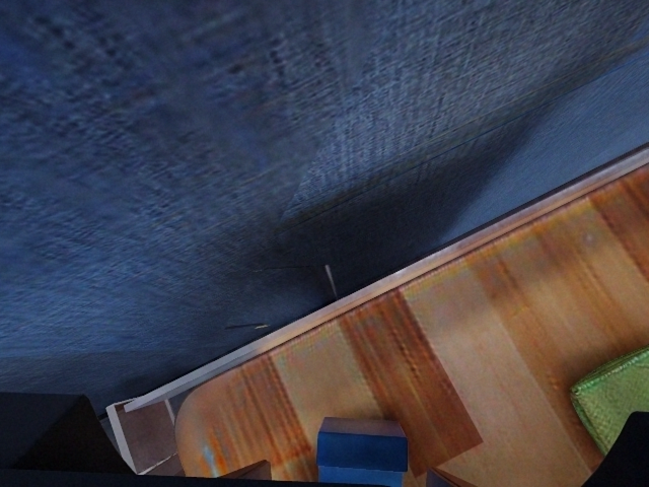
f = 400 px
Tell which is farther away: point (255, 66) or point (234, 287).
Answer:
point (234, 287)
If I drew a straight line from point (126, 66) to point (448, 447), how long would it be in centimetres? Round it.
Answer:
16cm
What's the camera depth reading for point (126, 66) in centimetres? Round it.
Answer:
9cm
